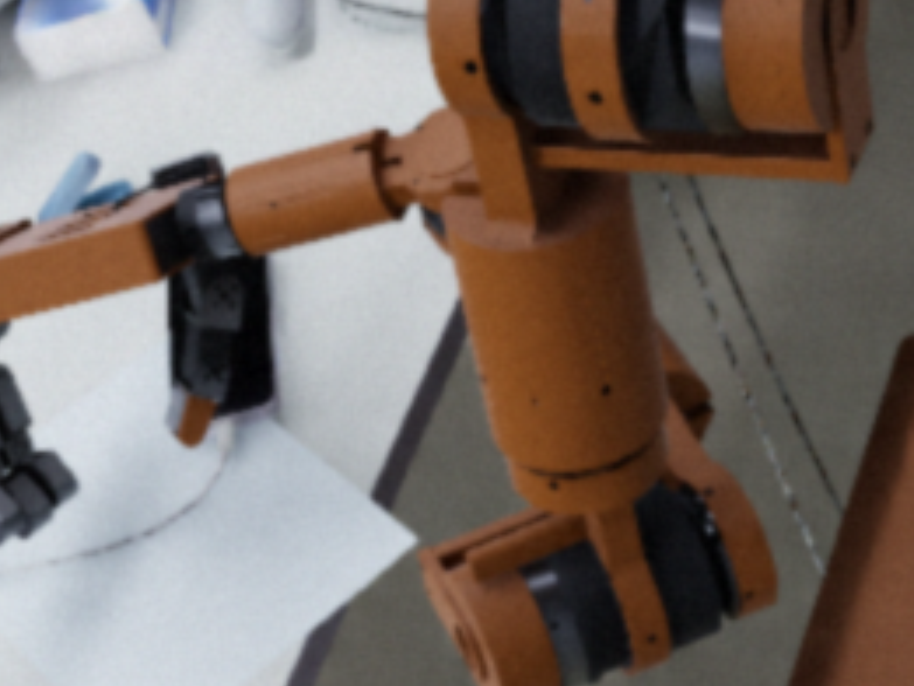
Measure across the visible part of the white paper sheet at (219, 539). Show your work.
Real span ≈ 21.0 cm
Edge pixels: (48, 678), (319, 458)
Apparent span = √((319 - 48)² + (678 - 458)²) = 349 px
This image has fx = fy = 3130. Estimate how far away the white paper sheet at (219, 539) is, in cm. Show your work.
Depth = focal length × real span / apparent span = 3130 × 21.0 / 349 = 188.3 cm
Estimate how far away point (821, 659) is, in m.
2.209
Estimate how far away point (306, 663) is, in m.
1.790
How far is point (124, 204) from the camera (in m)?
1.790
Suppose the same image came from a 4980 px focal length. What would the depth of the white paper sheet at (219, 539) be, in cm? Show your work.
Depth = focal length × real span / apparent span = 4980 × 21.0 / 349 = 299.7 cm
